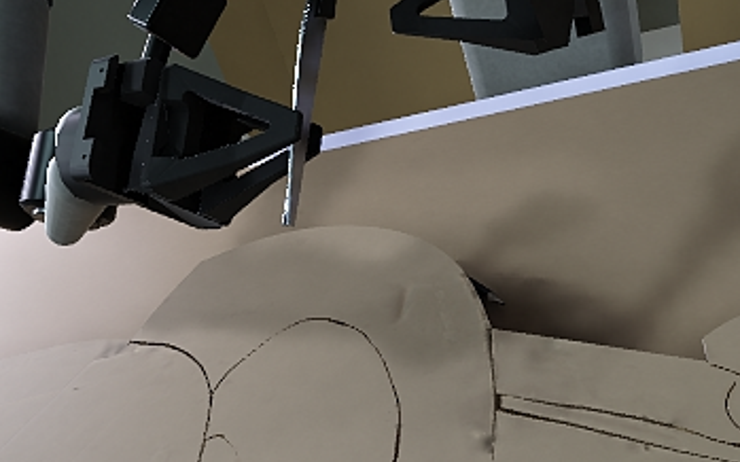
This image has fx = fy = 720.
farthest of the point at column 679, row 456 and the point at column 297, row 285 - The point at column 297, row 285
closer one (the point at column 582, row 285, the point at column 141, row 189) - The point at column 141, row 189
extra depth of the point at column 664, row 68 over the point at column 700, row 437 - 30 centimetres
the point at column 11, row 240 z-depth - 78 centimetres
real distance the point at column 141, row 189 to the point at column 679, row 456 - 27 centimetres
